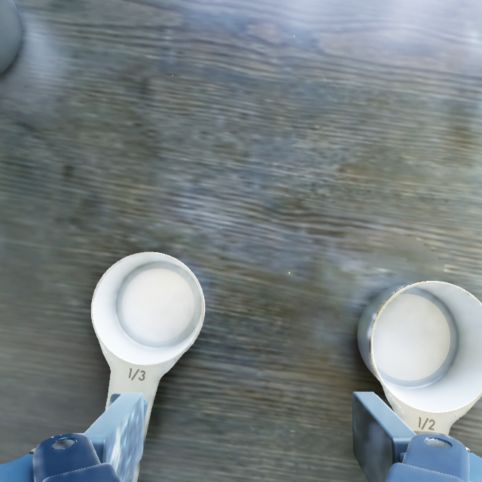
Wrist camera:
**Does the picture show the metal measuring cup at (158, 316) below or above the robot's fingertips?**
above

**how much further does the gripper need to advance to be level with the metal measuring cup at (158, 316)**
104 millimetres

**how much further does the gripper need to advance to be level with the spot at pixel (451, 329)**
106 millimetres

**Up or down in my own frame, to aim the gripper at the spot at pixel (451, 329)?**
up

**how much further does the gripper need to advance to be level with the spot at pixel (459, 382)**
91 millimetres

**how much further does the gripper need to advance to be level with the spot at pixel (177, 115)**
107 millimetres

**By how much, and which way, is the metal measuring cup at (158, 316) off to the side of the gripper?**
55 millimetres to the left

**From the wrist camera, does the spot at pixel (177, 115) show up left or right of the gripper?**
left

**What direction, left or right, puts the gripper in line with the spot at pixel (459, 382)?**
right

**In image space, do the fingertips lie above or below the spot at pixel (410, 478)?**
above

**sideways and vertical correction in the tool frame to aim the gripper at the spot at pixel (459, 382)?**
128 millimetres to the right; 14 millimetres down

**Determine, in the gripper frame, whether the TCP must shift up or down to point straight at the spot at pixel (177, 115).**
up

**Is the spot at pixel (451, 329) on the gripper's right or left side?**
right

